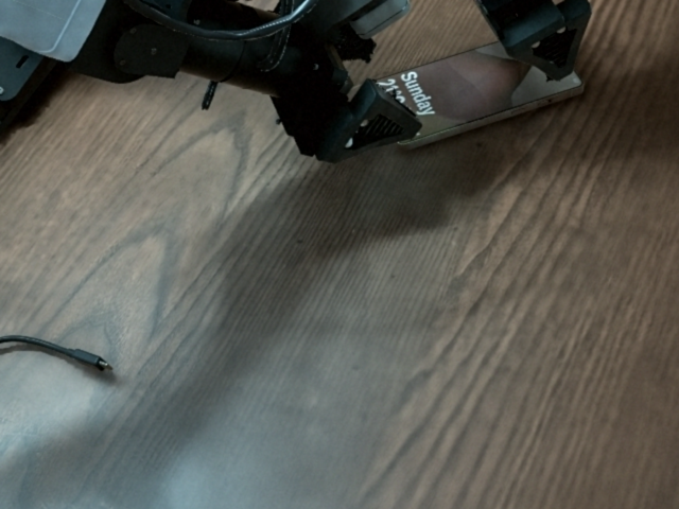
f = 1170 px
> How far apart are pixel (x=372, y=101) and pixel (x=452, y=478) in real space, point to point in meters?
0.261
> the depth at pixel (x=606, y=354) in meters?
0.798
> What's the as-the-crow-flies distance from pixel (x=247, y=27) to pixel (x=606, y=354) in meters?
0.331
> 0.4 metres: is pixel (x=247, y=27) farther than that from the camera? Return a boolean.
True
> Compute the depth of pixel (x=634, y=144) in camera coordinates. Answer in meters.
0.912
> What distance is pixel (x=452, y=478) from the camera at in meters?
0.751
